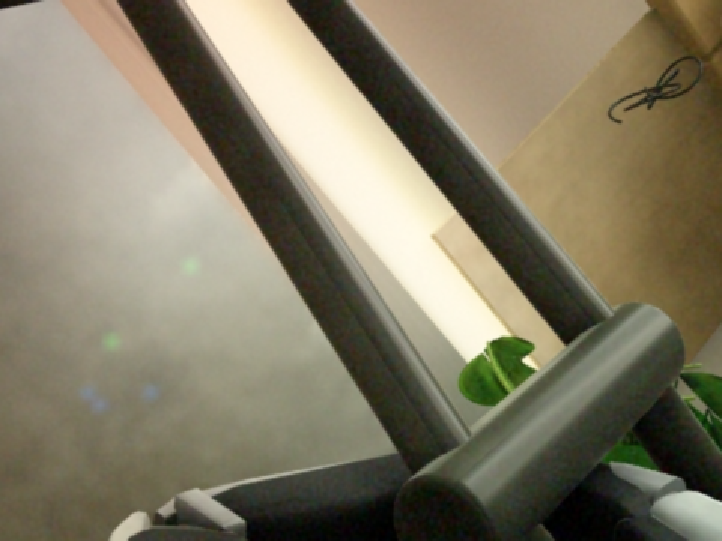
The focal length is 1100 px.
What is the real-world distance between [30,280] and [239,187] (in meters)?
0.646

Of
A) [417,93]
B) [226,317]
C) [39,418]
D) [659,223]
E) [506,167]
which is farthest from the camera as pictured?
[659,223]

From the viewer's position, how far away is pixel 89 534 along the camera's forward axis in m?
0.779

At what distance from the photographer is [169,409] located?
31.85 inches

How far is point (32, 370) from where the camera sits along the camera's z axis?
0.772 metres

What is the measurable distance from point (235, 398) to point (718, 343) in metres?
1.450

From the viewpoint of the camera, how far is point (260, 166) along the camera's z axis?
16.5 centimetres

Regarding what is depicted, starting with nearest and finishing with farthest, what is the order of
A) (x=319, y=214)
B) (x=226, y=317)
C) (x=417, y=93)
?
(x=319, y=214), (x=417, y=93), (x=226, y=317)

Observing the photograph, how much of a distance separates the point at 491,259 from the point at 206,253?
1127 millimetres

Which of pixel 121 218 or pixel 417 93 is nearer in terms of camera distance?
pixel 417 93

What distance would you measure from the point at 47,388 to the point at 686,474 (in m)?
0.662

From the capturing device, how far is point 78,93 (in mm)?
799

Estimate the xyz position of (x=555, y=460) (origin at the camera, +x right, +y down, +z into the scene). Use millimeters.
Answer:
(26, 25, 144)

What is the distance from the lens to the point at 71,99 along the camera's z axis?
2.613 feet

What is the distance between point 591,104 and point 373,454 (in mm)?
1299

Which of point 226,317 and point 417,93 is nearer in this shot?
point 417,93

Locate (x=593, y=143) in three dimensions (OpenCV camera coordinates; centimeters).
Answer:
(42.9, -23.5, 201.2)

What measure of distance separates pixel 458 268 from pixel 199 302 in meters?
1.100

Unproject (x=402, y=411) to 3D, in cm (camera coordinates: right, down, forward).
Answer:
(0.5, 1.9, 14.5)

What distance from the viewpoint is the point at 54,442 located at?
77.4 centimetres

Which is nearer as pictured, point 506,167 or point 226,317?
point 226,317

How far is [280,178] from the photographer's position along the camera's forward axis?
0.536ft

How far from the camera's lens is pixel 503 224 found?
18.1 cm
